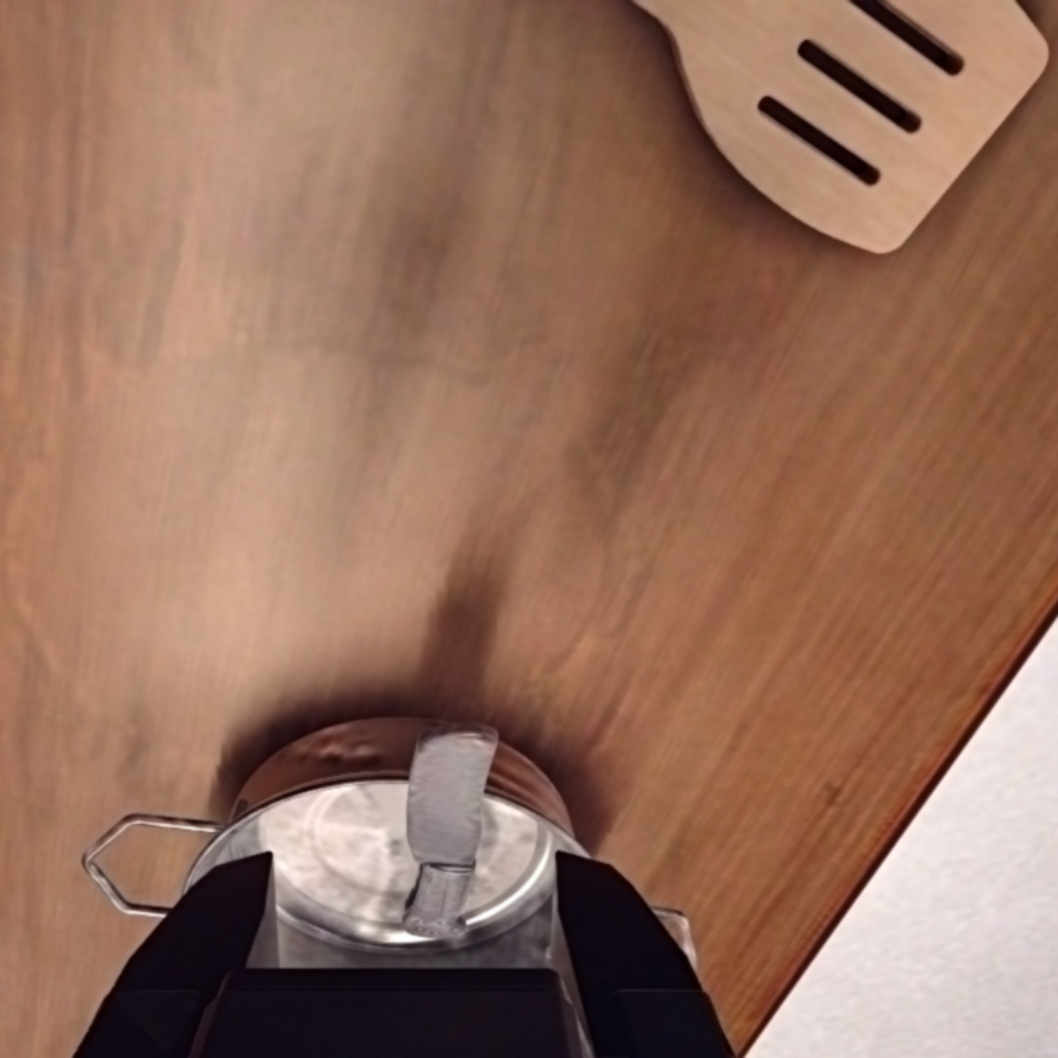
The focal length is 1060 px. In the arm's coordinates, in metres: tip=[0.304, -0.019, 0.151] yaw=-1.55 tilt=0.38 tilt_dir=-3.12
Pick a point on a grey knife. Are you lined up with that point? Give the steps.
Grey knife: at (440, 772)
Where the gripper would land: (426, 568)
Gap right in the image ≈ 0.003 m
Gap up in the image ≈ -0.019 m
Image right, in the arm's axes = (cos(yaw), sin(yaw)) = (cos(-1.55), sin(-1.55)) = (0.021, -1.000)
Image up, in the arm's axes = (-sin(yaw), cos(yaw)) = (1.000, 0.021)
Move = gap right × image right + gap up × image up = 0.003 × (0.021, -1.000) + (-0.019) × (1.000, 0.021) = (-0.019, -0.003) m
New position = tip + move = (0.304, -0.019) + (-0.019, -0.003) = (0.285, -0.022) m
Distance to move = √((-0.019)² + (-0.003)²) = 0.019 m
Lined up (within 0.02 m)? 0.019 < 0.02, so yes
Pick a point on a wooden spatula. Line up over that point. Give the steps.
Wooden spatula: at (744, 58)
Where the gripper would land: (426, 568)
Gap right in the image ≈ 0.049 m
Gap up in the image ≈ 0.103 m
Image right, in the arm's axes = (cos(yaw), sin(yaw)) = (cos(-1.55), sin(-1.55)) = (0.021, -1.000)
Image up, in the arm's axes = (-sin(yaw), cos(yaw)) = (1.000, 0.021)
Move = gap right × image right + gap up × image up = 0.049 × (0.021, -1.000) + 0.103 × (1.000, 0.021) = (0.104, -0.047) m
New position = tip + move = (0.304, -0.019) + (0.104, -0.047) = (0.408, -0.066) m
Distance to move = √(0.104² + (-0.047)²) = 0.114 m
Already lined up (within 0.02 m)? 0.114 ≥ 0.02, so no
